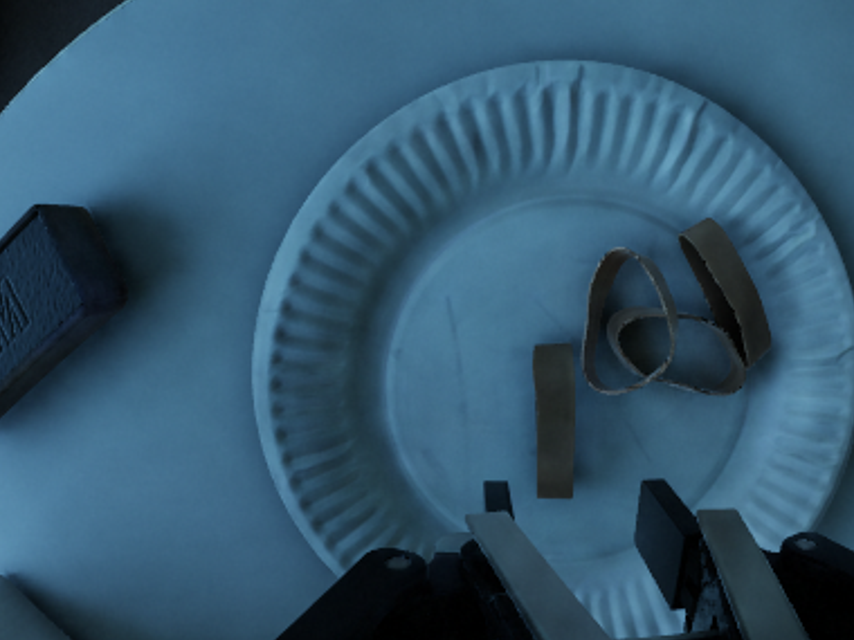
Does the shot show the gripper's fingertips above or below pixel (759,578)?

In the shot, the gripper's fingertips are above pixel (759,578).

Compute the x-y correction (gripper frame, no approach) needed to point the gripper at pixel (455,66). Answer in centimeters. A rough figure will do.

Aligning the claw with pixel (455,66) in gripper coordinates takes 3 centimeters left and 14 centimeters up.

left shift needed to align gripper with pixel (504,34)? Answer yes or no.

Yes.

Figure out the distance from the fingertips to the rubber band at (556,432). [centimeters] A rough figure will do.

The gap between the jaw tips and the rubber band at (556,432) is about 4 centimeters.

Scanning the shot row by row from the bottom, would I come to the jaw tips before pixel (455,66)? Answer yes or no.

Yes.

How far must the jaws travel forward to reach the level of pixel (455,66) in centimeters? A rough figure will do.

The fingertips would draw even with pixel (455,66) after a forward move of 6 centimeters.

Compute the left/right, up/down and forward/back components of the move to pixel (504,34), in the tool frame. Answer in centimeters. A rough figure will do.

Measured from the fingertips in gripper coordinates, pixel (504,34) lies 2 centimeters left, 15 centimeters up and 6 centimeters forward.

